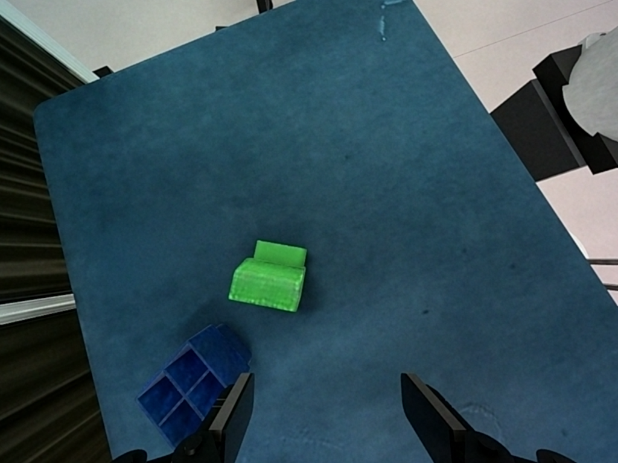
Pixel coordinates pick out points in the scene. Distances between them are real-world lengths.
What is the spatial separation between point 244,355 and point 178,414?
65mm

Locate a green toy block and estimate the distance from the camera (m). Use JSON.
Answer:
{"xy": [269, 277], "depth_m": 0.165}

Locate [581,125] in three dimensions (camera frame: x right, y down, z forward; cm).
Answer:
(34.6, -13.5, 22.9)

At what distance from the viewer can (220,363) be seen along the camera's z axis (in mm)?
164

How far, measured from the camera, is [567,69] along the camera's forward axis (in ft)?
0.776

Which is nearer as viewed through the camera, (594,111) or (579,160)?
(594,111)

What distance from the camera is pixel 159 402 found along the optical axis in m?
0.160

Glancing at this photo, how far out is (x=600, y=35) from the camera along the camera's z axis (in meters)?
0.241

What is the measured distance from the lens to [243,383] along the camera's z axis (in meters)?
0.094

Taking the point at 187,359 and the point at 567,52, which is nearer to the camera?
the point at 187,359

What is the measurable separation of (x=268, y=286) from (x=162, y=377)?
139mm

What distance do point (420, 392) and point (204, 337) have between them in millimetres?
177

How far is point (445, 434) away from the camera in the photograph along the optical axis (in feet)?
0.232

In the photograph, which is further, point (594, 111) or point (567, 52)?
point (567, 52)

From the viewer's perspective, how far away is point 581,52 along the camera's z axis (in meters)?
0.240

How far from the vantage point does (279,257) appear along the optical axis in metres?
0.200

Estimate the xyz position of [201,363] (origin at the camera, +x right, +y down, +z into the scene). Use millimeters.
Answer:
(-110, 136, 185)

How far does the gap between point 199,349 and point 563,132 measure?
0.512 metres
